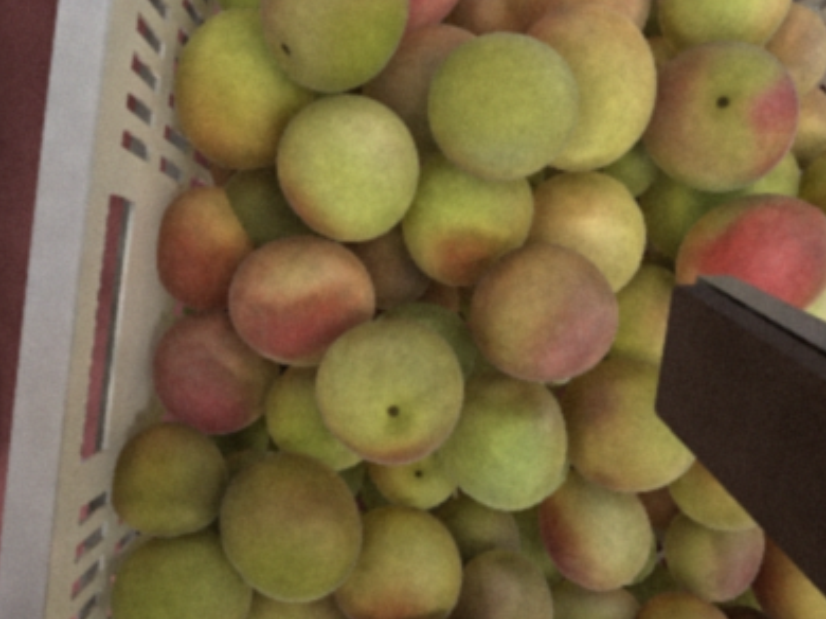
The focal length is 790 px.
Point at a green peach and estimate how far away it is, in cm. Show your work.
Position in the image: (479, 119)
Opposite edges: (428, 105), (577, 105)
Apparent size = 577 - 428 = 149 px
Physical size ~ 5.2 cm
Distance = focal length * physical size / apparent size = 790 * 5.2 / 149 = 27.6 cm
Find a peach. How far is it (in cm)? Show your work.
Position in the image: (365, 155)
Opposite edges: (296, 114), (400, 218)
Apparent size = sqrt((400 - 296)**2 + (218 - 114)**2) = 147 px
Physical size ~ 5.5 cm
Distance = focal length * physical size / apparent size = 790 * 5.5 / 147 = 29.6 cm
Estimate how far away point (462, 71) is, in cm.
27.7
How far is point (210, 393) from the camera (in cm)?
32.2
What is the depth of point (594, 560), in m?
0.34
